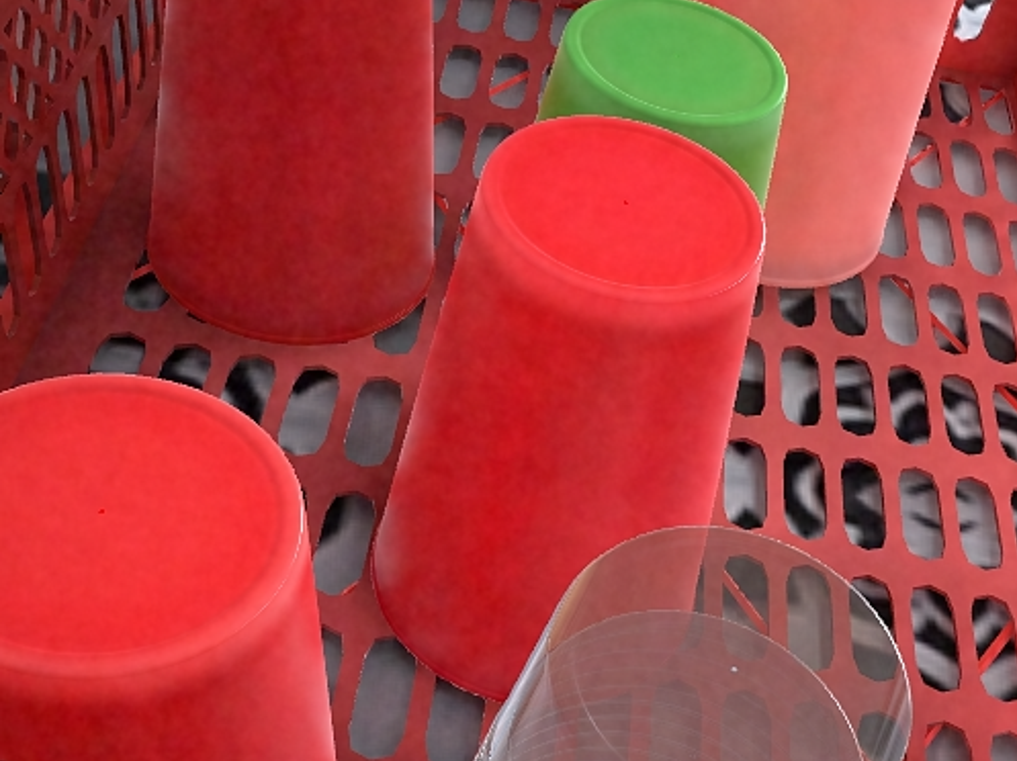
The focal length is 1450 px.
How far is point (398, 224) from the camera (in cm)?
35.7
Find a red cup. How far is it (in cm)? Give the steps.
Pixel: (475, 559)
Edge pixels: (492, 699), (659, 127)
Span in pixels = sqrt((659 - 492)**2 + (699 - 127)**2) = 596 px
True span ~ 12.2 cm
Depth = focal length * true span / span in pixels = 1450 * 12.2 / 596 = 29.7 cm
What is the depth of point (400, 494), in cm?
30.1
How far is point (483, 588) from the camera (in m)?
0.29
